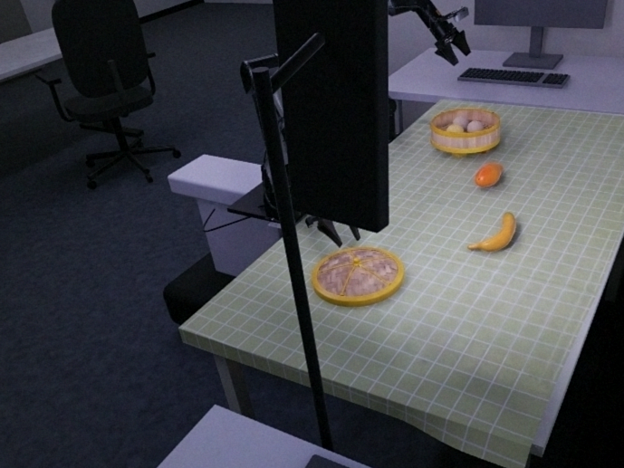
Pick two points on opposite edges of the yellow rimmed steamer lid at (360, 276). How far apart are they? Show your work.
True size ≈ 22.0 cm
Edges: (311, 276), (404, 276)
Size in the image = 404 - 311 = 93 px
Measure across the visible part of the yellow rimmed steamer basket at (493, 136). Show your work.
True size ≈ 21.2 cm
Edges: (431, 130), (499, 130)
Size in the image = 499 - 431 = 68 px
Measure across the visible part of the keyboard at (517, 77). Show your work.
True size ≈ 42.5 cm
Edges: (461, 74), (566, 81)
Size in the image = √((566 - 461)² + (81 - 74)²) = 105 px
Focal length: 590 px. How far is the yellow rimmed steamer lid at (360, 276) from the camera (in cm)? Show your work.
Depth = focal length × true size / size in the image = 590 × 22.0 / 93 = 139.6 cm
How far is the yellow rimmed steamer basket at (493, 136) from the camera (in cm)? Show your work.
Depth = focal length × true size / size in the image = 590 × 21.2 / 68 = 183.9 cm
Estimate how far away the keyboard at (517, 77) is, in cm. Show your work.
Depth = focal length × true size / size in the image = 590 × 42.5 / 105 = 238.8 cm
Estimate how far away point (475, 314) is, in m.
1.262
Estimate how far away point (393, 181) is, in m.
1.797
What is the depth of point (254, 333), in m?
1.280
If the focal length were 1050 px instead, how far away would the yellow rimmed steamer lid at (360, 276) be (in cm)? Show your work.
Depth = focal length × true size / size in the image = 1050 × 22.0 / 93 = 248.4 cm
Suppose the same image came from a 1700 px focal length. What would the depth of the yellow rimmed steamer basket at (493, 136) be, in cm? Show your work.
Depth = focal length × true size / size in the image = 1700 × 21.2 / 68 = 530.0 cm
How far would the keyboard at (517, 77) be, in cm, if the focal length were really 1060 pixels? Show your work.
Depth = focal length × true size / size in the image = 1060 × 42.5 / 105 = 429.0 cm
